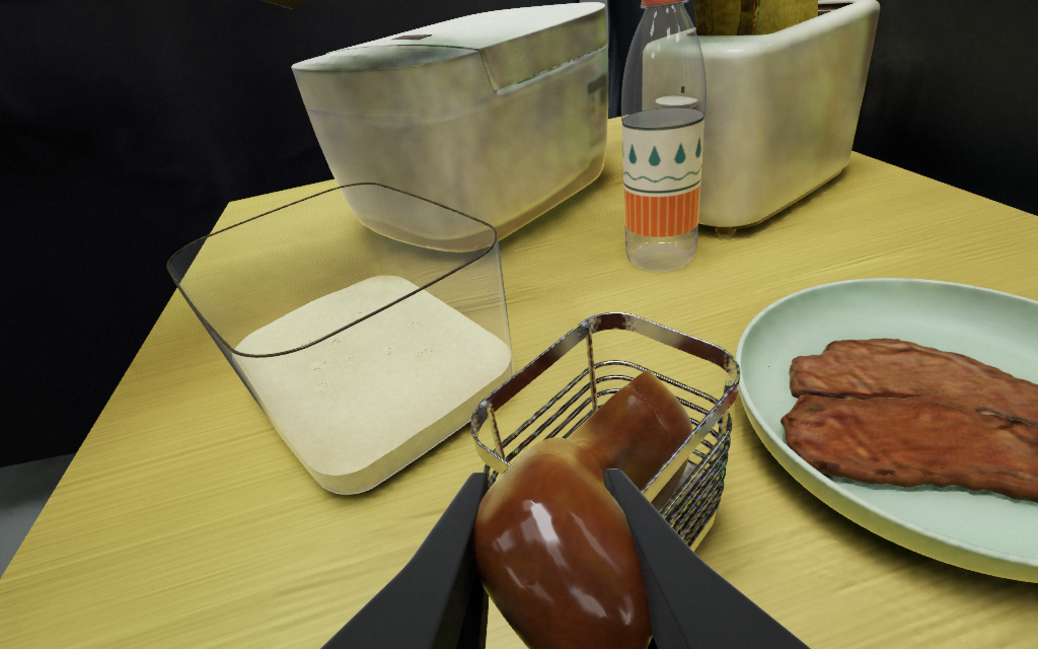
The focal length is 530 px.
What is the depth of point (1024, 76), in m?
0.51
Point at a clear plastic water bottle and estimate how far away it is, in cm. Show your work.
Pixel: (654, 56)
Edge pixels: (622, 135), (703, 135)
Apparent size = 703 - 622 = 81 px
True size ≈ 6.1 cm
Depth = focal length · true size / apparent size = 530 · 6.1 / 81 = 39.9 cm
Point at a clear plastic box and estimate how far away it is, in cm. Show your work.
Pixel: (409, 356)
Edge pixels: (247, 389), (488, 223)
Apparent size = √((488 - 247)² + (389 - 223)²) = 293 px
True size ≈ 16.6 cm
Depth = focal length · true size / apparent size = 530 · 16.6 / 293 = 30.0 cm
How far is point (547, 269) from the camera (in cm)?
50.0
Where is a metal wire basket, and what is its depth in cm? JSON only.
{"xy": [692, 519], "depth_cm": 22.3}
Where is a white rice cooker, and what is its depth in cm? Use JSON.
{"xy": [496, 114], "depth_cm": 46.4}
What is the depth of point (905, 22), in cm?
58.9
